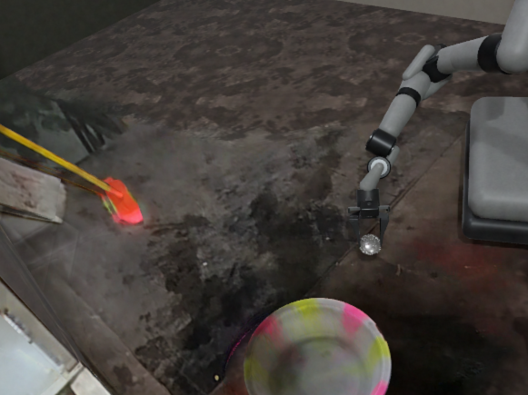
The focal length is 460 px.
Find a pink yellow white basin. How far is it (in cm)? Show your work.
Pixel: (295, 374)
Edges: (243, 357), (390, 357)
Apparent size = 390 - 243 = 147 px
True size ≈ 31.7 cm
Depth = focal length * true size / apparent size = 460 * 31.7 / 147 = 99.2 cm
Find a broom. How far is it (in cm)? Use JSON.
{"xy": [116, 192], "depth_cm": 160.6}
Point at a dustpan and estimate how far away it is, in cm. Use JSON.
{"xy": [4, 181], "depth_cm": 164.2}
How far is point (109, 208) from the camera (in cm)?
168.2
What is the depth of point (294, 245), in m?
1.376
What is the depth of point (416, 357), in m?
1.057
